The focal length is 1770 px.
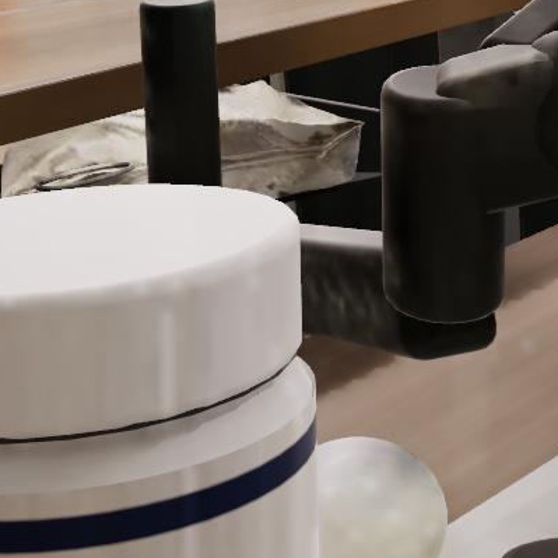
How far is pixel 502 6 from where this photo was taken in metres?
1.175

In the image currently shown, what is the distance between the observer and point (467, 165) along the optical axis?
601 millimetres

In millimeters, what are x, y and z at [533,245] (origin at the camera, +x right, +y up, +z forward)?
(168, 22, 1173)

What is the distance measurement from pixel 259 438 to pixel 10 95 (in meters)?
0.501

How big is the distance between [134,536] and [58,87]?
537 mm

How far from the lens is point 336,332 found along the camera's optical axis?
2.236 feet

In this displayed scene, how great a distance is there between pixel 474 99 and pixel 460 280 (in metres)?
0.062

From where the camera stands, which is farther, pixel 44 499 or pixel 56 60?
pixel 56 60

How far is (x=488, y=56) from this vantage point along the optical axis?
0.616 meters

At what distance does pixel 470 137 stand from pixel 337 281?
0.099 metres

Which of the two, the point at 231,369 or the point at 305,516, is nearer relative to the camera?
the point at 231,369

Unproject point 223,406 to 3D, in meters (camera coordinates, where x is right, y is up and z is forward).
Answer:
(-0.011, -0.026, 0.356)

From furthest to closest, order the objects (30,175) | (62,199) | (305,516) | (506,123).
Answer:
1. (30,175)
2. (506,123)
3. (62,199)
4. (305,516)

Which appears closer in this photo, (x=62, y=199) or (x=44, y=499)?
(x=44, y=499)

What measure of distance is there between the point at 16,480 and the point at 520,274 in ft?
2.598

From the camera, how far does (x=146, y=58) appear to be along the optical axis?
81.7cm

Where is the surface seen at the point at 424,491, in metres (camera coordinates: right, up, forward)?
(0.053, -0.077, 0.645)

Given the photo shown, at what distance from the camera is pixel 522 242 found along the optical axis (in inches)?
46.55

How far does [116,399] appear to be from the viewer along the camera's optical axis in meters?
0.338

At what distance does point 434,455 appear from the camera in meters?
0.813

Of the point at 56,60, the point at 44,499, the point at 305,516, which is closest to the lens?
the point at 44,499

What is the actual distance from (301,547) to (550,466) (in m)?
0.424

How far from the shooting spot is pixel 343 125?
260.7cm
